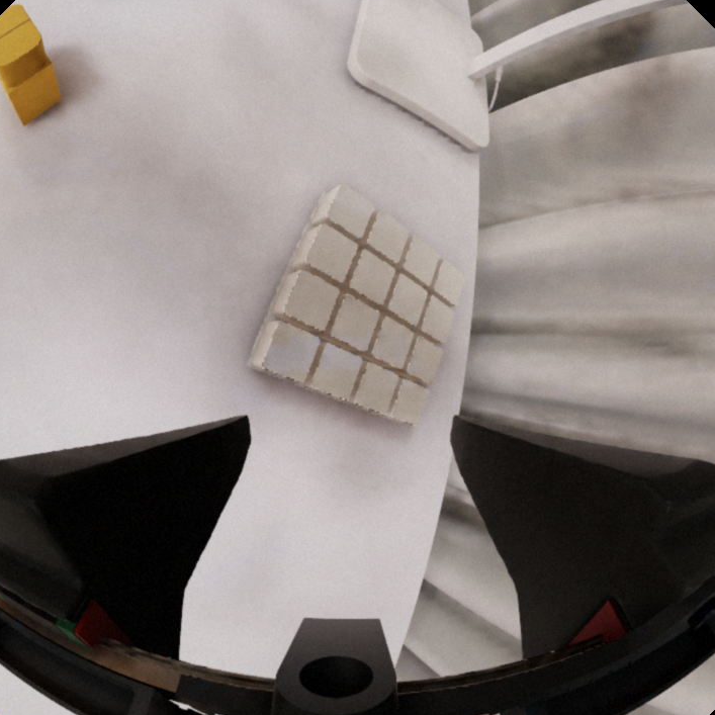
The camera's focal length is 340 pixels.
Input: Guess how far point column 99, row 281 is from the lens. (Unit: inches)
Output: 5.8 inches
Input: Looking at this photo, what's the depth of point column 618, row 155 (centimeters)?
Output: 25.0 centimeters
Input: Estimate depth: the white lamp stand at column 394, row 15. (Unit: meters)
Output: 0.213 meters
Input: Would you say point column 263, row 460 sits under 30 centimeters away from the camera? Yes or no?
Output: yes
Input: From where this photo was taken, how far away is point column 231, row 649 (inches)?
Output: 7.7 inches
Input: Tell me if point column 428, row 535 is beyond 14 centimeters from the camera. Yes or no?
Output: yes
